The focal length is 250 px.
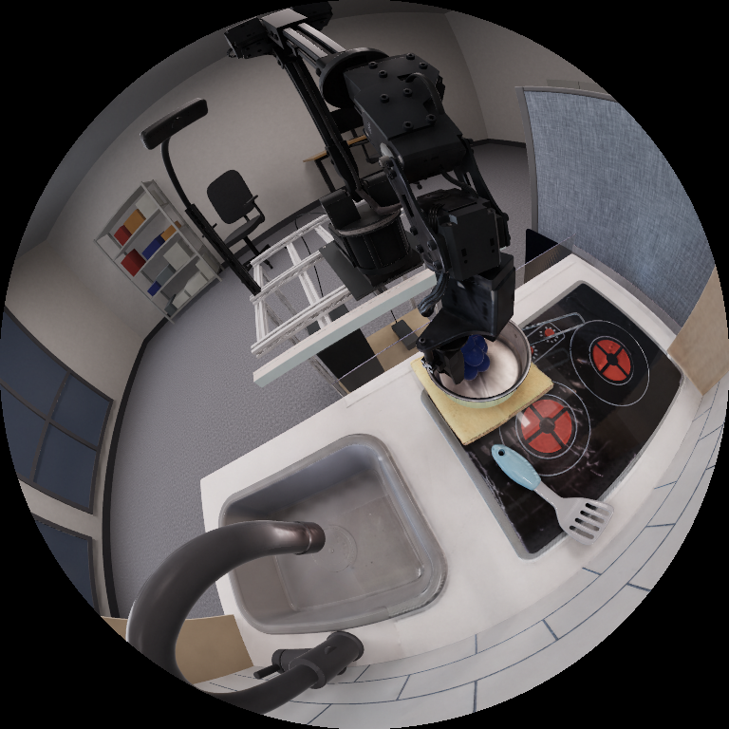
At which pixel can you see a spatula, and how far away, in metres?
(530,479), 0.154 metres

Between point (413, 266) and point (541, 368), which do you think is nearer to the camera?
point (541, 368)

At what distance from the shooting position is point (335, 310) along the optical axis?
862 mm

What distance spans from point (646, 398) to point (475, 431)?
19.7cm

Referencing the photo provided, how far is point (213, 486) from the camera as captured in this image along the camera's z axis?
0.278 m

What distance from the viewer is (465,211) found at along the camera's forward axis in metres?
0.091

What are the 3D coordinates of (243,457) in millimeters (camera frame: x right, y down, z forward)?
(-158, 121, 287)

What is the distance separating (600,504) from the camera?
0.112m

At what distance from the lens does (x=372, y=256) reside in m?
0.326

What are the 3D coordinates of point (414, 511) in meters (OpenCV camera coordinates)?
(0.041, 0.122, 0.182)

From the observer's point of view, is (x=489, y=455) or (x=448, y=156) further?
(x=489, y=455)

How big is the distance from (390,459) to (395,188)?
21.0cm

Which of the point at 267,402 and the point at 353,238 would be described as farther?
the point at 267,402

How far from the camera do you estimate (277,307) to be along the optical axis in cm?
175.5

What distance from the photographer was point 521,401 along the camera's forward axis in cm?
19.2

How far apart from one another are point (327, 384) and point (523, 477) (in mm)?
1045

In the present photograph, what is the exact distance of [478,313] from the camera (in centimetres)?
14.4

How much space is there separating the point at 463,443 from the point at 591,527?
0.480 feet
